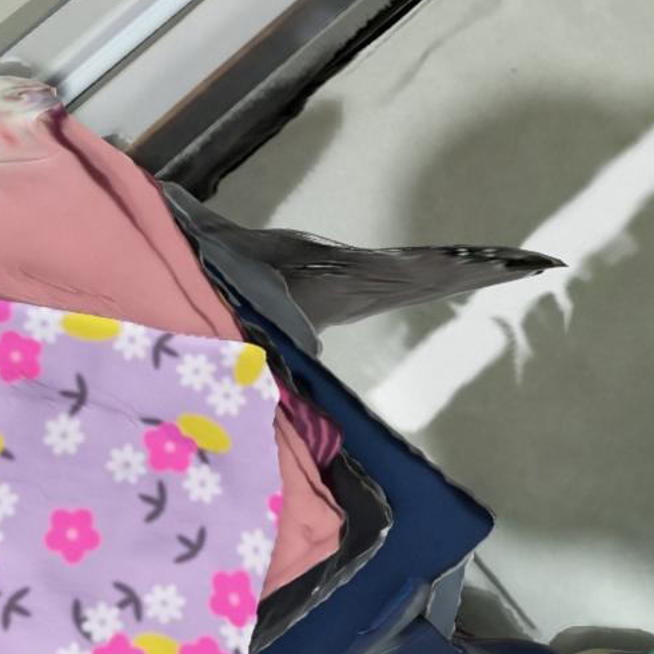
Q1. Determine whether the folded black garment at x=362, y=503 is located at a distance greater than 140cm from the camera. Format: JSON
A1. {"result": false}

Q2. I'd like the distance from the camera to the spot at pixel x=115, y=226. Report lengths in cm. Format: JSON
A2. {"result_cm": 92.0}

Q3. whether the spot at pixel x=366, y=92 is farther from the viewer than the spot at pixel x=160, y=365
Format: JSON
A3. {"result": true}

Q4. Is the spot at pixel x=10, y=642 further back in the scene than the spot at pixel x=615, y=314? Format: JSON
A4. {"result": false}

